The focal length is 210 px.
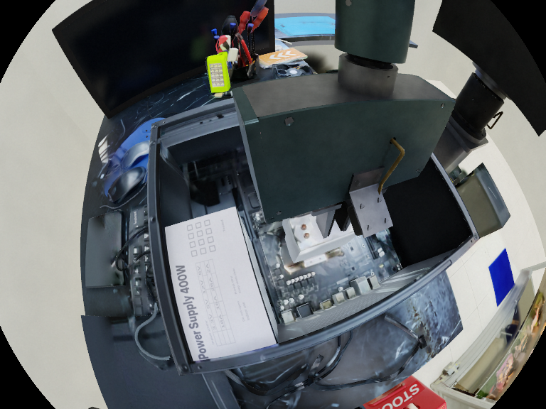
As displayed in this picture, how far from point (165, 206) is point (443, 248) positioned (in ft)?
1.32

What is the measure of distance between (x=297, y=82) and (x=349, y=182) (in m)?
0.07

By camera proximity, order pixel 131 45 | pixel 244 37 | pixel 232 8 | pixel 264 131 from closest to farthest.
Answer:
pixel 264 131 → pixel 131 45 → pixel 232 8 → pixel 244 37

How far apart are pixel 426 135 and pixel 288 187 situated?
0.11m

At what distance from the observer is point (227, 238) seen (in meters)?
0.19

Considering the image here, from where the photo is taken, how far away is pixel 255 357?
0.13 meters

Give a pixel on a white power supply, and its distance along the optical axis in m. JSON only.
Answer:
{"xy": [217, 241], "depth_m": 0.187}

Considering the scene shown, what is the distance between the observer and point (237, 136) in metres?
0.33

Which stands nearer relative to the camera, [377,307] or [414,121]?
[414,121]

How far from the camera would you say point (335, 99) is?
8.6cm

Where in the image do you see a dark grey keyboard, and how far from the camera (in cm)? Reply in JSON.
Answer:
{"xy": [138, 304], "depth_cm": 30.1}

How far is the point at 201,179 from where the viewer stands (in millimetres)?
390

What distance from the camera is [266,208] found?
0.424ft

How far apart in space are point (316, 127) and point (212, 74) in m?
0.60

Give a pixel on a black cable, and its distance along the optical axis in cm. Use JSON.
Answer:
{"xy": [281, 385], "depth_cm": 24.9}

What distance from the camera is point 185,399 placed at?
0.23 meters

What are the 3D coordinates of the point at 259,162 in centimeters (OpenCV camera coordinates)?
(-0.7, -2.0, 9.7)

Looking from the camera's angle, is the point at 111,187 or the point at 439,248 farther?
the point at 111,187

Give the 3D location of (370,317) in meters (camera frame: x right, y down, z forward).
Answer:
(0.082, 0.095, 0.142)

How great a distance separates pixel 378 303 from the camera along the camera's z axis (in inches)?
5.77
